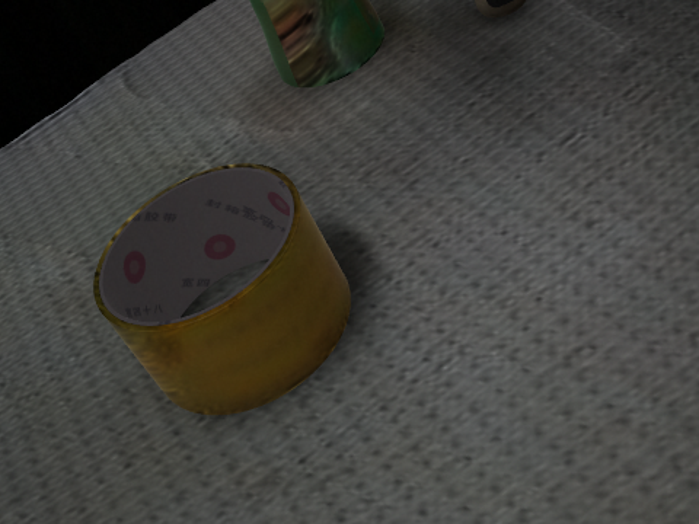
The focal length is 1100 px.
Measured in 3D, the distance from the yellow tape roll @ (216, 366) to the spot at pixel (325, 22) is two hundred eight millimetres.
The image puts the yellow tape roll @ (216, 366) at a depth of three hundred ninety-five millimetres.
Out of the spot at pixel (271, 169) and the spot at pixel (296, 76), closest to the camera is the spot at pixel (271, 169).
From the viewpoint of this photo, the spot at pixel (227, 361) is three hundred ninety-four millimetres away.
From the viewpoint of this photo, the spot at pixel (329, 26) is five hundred thirty-three millimetres away.
